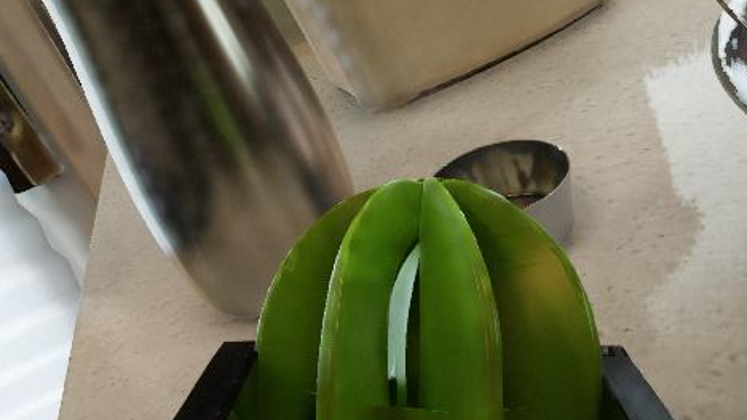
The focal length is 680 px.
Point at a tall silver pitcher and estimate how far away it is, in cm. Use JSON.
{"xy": [216, 79], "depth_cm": 23.0}
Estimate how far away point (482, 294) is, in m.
0.09
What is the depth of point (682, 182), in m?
0.27
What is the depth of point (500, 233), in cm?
11.0
